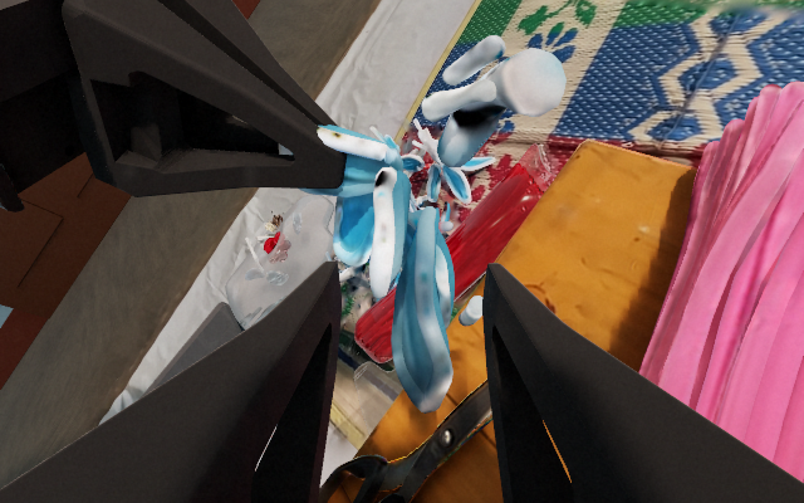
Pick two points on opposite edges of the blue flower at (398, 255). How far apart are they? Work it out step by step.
Real span ≈ 7.5 cm
Opposite edges: (330, 124), (449, 353)
Apparent span = √((449 - 330)² + (353 - 124)²) = 258 px
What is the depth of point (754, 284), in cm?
12.2
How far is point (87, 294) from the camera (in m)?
1.724
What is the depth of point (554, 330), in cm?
7.8
